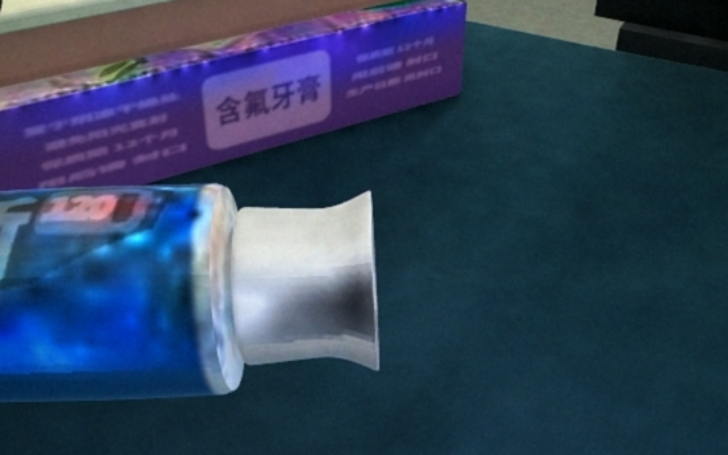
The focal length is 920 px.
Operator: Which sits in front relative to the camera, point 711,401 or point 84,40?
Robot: I'd say point 711,401.
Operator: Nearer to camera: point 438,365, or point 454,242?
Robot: Closer: point 438,365
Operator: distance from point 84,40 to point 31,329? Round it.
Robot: ~17 cm
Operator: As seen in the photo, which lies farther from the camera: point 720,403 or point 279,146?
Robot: The more distant is point 279,146.
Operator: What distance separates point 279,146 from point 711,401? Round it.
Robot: I get 18 cm.
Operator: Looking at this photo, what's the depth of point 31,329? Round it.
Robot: Its depth is about 15 cm.
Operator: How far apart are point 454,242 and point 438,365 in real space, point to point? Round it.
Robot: Estimated: 6 cm.
